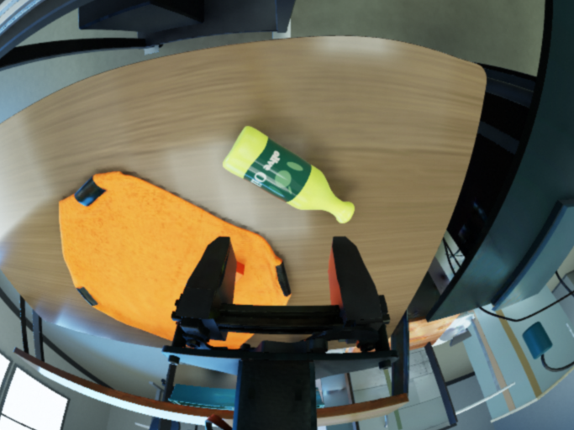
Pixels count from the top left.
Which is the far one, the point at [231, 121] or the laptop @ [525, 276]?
The laptop @ [525, 276] is farther.

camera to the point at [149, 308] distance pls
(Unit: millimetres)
Depth: 299 mm.

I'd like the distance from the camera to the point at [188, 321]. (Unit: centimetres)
Approximately 9.7 cm.

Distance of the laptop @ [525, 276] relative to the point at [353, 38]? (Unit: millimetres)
roughly 695 mm

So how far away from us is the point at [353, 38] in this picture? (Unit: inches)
Roughly 5.4 in from the viewpoint.

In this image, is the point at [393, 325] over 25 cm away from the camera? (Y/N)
Y

